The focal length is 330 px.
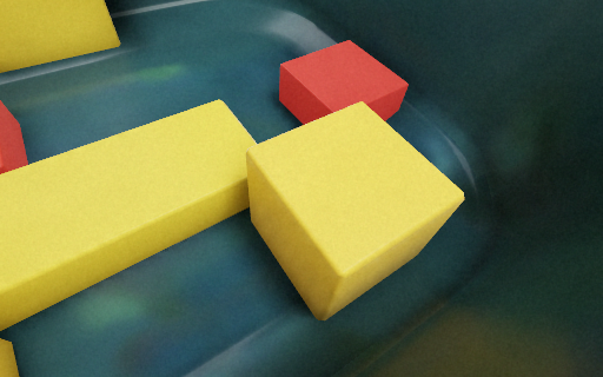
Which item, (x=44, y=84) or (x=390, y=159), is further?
(x=44, y=84)

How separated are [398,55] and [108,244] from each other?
0.096 m

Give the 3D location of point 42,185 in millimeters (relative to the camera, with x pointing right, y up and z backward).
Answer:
(-53, 1, -68)

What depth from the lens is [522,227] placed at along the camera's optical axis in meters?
0.068

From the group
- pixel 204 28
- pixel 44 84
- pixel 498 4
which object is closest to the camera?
pixel 498 4

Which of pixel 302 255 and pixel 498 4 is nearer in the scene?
pixel 302 255

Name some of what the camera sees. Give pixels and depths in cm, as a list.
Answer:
- yellow cube [349, 225]: 5.3 cm

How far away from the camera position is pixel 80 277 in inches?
2.56

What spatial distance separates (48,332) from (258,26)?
0.394ft

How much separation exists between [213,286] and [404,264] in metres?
0.043

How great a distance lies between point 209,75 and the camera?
0.115 metres

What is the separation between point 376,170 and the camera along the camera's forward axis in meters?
0.060

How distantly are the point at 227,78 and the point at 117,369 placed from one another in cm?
9.0

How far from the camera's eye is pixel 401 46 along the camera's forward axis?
104 millimetres

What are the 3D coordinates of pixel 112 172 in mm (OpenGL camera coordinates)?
(-41, 3, -72)

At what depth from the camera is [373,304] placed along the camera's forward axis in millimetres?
69

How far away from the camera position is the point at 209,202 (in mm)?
72

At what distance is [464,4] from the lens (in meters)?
0.087
